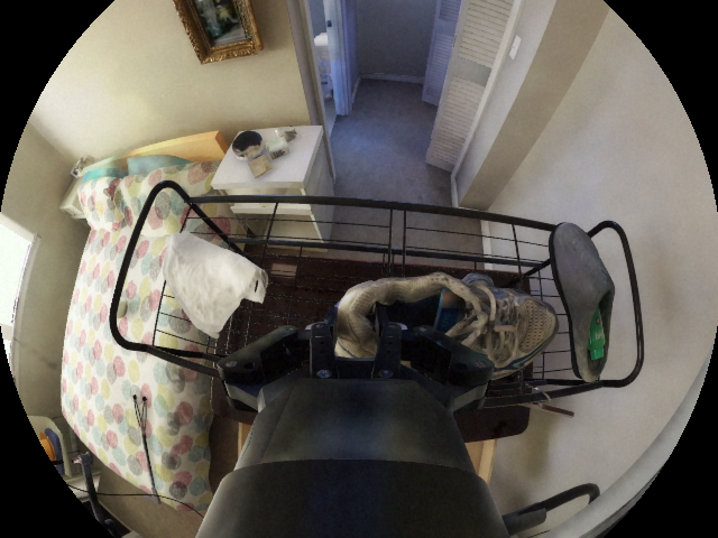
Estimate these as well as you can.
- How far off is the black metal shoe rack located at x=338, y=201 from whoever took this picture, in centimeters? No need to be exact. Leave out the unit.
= 38
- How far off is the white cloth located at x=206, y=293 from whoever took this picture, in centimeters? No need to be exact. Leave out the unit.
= 31
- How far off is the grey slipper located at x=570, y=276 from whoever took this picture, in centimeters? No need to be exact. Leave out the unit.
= 28
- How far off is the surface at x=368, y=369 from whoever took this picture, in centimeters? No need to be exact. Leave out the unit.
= 11
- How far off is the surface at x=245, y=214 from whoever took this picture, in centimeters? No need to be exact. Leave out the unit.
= 124
